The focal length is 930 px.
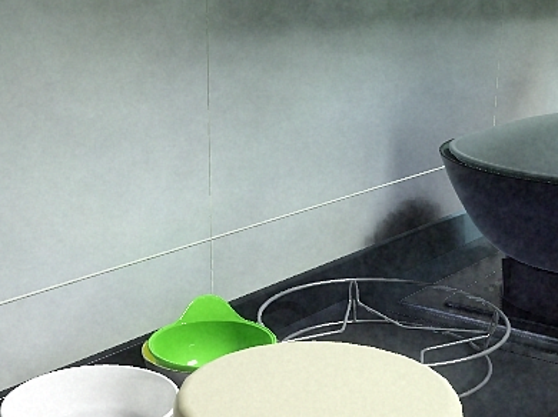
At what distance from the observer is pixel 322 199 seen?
3.310 ft

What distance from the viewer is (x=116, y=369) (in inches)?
28.91

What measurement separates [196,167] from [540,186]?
0.32 metres

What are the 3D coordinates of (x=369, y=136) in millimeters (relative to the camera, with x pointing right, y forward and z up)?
(104, 1065, 82)

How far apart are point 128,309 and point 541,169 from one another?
1.348 feet

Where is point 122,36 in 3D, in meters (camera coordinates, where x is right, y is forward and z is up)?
(-0.125, 0.750, 0.137)

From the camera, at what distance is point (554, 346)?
3.014 feet

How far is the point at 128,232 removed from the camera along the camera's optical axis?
786mm

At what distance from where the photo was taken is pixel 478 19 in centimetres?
123.3

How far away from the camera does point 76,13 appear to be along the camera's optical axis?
0.71m

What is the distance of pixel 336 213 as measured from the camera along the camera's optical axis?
1036 millimetres

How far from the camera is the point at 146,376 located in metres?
0.72

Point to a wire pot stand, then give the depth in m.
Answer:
(478, 387), 0.816 m

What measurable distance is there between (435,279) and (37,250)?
0.57 m
